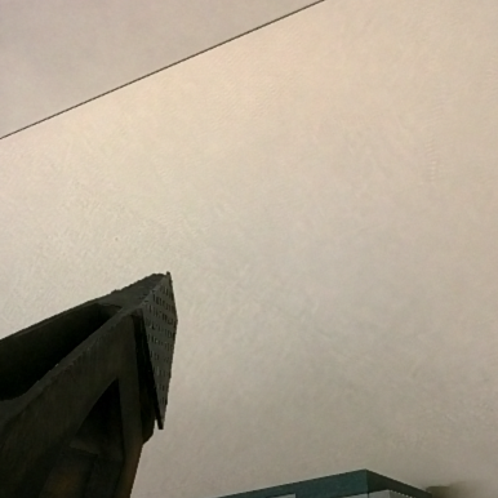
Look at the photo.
Relative to the gripper, where exactly is the surface at column 493, row 434: left/right, above/below, ahead/behind, in meters?
0.084 right, then 0.216 down, then 0.199 forward

